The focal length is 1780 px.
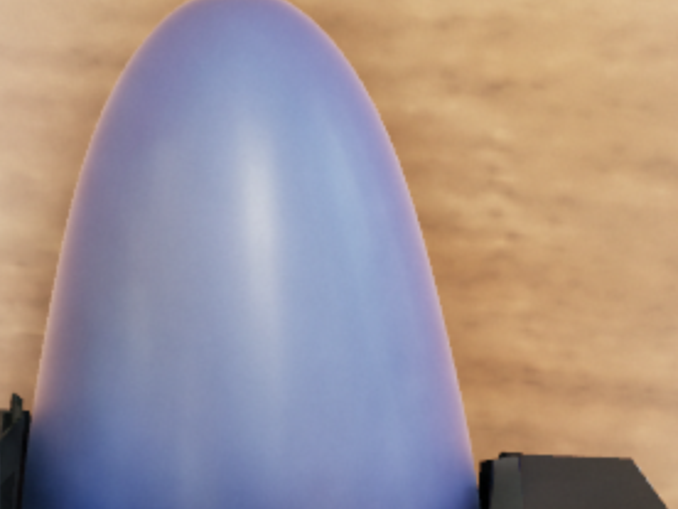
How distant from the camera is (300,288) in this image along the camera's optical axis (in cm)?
12.8

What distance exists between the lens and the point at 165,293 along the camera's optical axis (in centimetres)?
12.8

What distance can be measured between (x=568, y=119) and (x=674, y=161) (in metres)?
0.010

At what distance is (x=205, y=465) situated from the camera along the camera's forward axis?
127mm

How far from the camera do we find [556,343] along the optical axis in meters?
0.167

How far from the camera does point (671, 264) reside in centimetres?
16.4

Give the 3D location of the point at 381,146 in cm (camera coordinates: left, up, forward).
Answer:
(-0.3, 0.8, 13.5)

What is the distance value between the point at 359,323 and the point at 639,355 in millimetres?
47

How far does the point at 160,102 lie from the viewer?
0.426 ft

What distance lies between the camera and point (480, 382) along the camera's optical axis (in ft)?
0.552

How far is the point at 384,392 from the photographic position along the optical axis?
13.1 cm

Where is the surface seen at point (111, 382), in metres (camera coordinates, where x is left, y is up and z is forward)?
(0.017, -0.009, 0.130)

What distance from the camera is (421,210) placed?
0.531 ft

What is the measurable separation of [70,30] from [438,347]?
0.045 m

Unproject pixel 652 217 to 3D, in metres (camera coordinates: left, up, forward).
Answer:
(-0.029, 0.003, 0.163)
